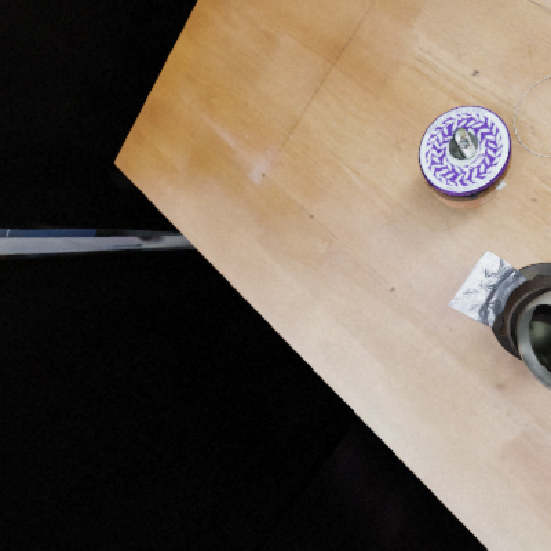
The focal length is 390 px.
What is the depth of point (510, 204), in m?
0.401
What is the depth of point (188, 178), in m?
0.564
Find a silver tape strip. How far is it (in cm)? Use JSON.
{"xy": [493, 277], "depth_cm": 41.3}
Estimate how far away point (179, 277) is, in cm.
94.8
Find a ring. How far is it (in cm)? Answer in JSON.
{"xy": [543, 342], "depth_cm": 33.3}
